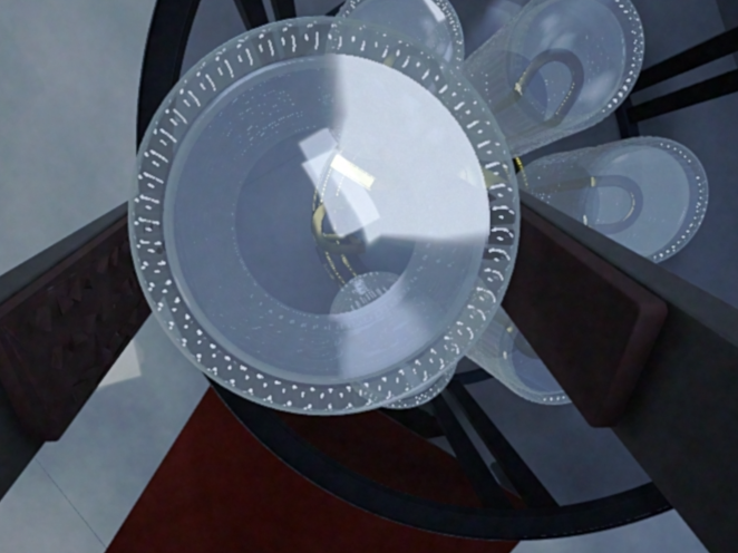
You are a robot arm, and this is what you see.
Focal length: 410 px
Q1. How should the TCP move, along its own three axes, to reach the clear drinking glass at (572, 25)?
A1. 12.3 centimeters to the right, then 5.3 centimeters up, then 15.1 centimeters forward

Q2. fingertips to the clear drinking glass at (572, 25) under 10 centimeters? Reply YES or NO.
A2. NO

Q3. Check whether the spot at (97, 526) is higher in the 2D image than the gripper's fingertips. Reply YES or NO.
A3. NO

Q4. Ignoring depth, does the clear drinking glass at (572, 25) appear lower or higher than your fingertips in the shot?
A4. higher

